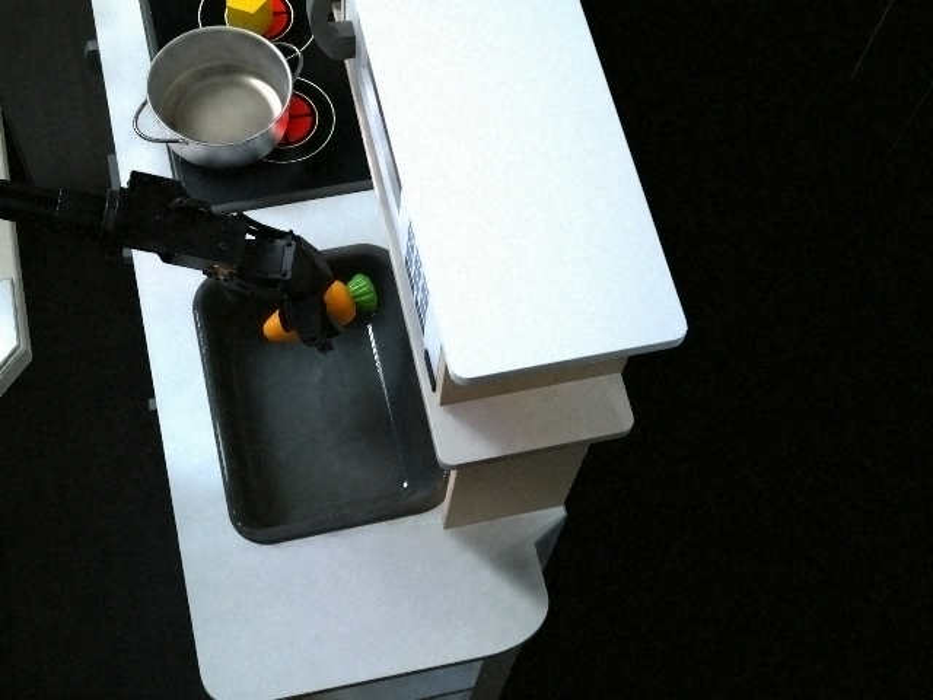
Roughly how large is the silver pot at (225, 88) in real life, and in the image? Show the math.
Actual size: about 12.2 cm
Edges: (147, 74), (288, 117)
Apparent size = sqrt((288 - 147)^2 + (117 - 74)^2) = 147 px
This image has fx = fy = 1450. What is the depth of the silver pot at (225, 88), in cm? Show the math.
Distance = focal length * actual size / apparent size = 1450 * 12.2 / 147 = 120.3 cm
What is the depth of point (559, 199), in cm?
78.4
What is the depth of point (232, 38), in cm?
124.6
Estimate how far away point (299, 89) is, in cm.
127.8
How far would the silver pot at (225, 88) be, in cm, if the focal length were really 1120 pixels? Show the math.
Distance = focal length * actual size / apparent size = 1120 * 12.2 / 147 = 93.0 cm
